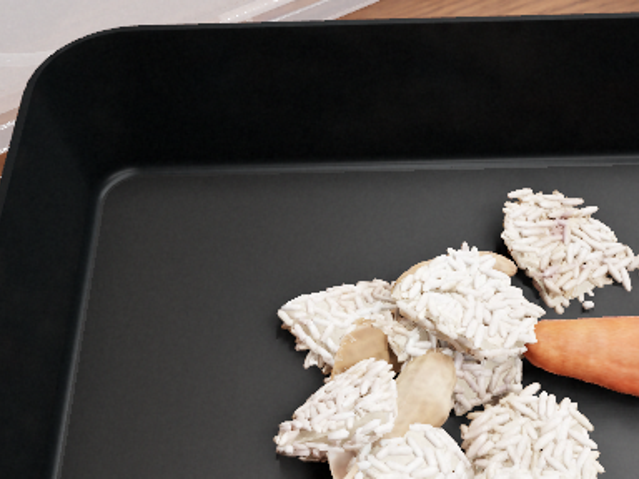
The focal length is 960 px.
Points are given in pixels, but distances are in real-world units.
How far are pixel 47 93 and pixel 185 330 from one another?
6.7 centimetres

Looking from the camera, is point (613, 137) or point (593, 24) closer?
point (593, 24)

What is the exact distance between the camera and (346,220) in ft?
0.828

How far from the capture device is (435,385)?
0.668ft

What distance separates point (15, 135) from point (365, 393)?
0.317 feet

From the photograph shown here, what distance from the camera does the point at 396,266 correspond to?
0.242 meters

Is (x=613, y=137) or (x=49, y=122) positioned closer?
(x=49, y=122)

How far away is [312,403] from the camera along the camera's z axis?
20.6 cm

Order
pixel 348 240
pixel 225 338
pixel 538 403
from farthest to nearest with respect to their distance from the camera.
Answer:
1. pixel 348 240
2. pixel 225 338
3. pixel 538 403

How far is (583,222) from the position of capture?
24.4cm

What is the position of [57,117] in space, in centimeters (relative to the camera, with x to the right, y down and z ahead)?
(-6.5, -3.0, 23.6)

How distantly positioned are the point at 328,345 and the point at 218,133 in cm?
7.3

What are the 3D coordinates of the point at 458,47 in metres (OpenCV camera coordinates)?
(0.035, -0.049, 0.245)

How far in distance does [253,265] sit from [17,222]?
62 millimetres

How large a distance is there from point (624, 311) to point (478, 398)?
0.048 metres

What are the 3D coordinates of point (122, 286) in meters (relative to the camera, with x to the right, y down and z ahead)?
(-0.049, 0.012, 0.237)

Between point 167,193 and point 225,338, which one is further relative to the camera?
point 167,193

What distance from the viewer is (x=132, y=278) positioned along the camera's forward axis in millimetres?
239

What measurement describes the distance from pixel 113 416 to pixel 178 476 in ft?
0.071

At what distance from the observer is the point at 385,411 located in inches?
7.37

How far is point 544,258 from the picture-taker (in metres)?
0.234

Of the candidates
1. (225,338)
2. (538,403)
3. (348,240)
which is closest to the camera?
(538,403)

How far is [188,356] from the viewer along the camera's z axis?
223mm
